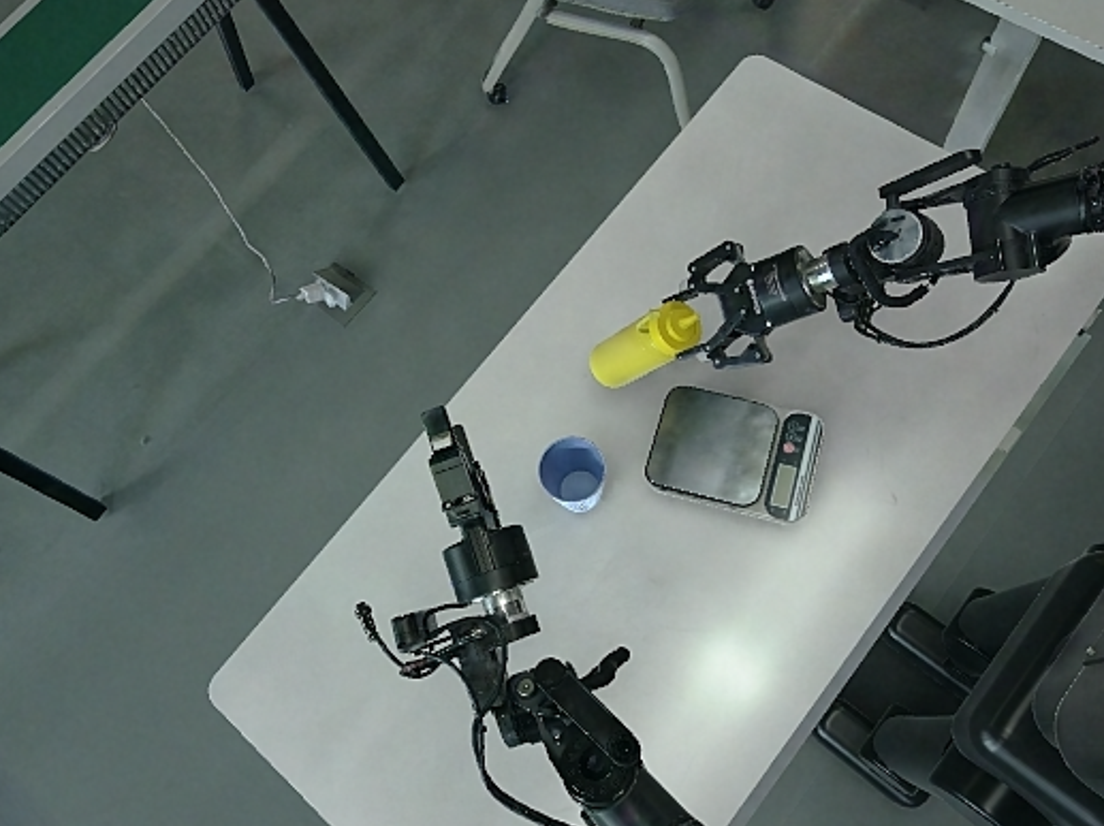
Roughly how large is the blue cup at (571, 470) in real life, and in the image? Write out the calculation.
Real span ≈ 8.7 cm
Opposite edges: (542, 456), (604, 487)
Apparent span = √((604 − 542)² + (487 − 456)²) = 69 px
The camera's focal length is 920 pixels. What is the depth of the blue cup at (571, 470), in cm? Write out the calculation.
Distance = focal length × real span / apparent span = 920 × 8.7 / 69 = 116.0 cm
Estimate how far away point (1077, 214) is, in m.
0.787
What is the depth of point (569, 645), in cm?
113.2
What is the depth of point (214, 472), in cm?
210.8
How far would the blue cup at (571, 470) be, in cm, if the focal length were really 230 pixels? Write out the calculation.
Distance = focal length × real span / apparent span = 230 × 8.7 / 69 = 29.0 cm
